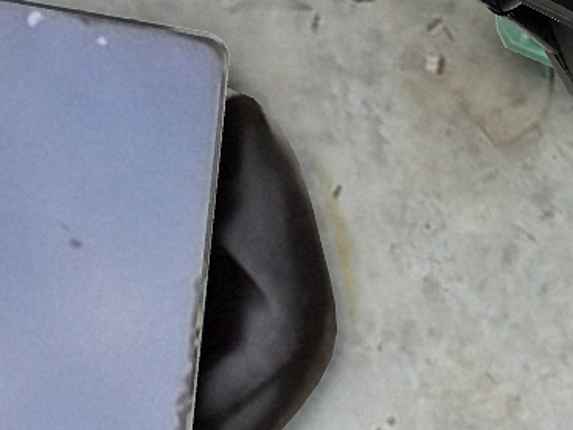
Operator: Camera distance of the blue-grey rectangular slab at (114, 273) (cm)? Leave out the unit.
Robot: 34.5
Operator: Ranking point (266, 312) and point (544, 11) by distance from the camera, which comes out farther?
Robot: point (266, 312)
Operator: Distance between point (440, 61) and the blue-grey rectangular slab at (114, 273) please
I need it in cm. Leave out the unit.
Robot: 12.2
Operator: If I drew a straight line from point (219, 143) to point (30, 154), how long would it be (cm)? Leave out the unit.
Robot: 5.2
